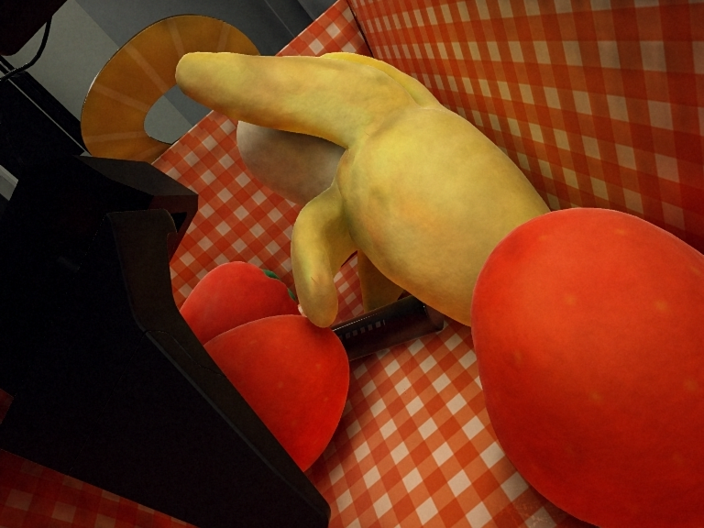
- Which object lies further away from the lens, the surface at (379, 466) or the surface at (187, 478)?
- I think the surface at (379, 466).
- From where this photo was taken, how far away is the surface at (588, 46) (millimetres)?
- The camera is 100mm from the surface at (588, 46).
- Where along the depth axis is the banana plush seen at (413, 191), counting from the camera (millimetres)?
- 130mm or so.
- Can you measure the banana plush seen at (413, 191) to the surface at (588, 46) (millimetres)?
- roughly 48mm
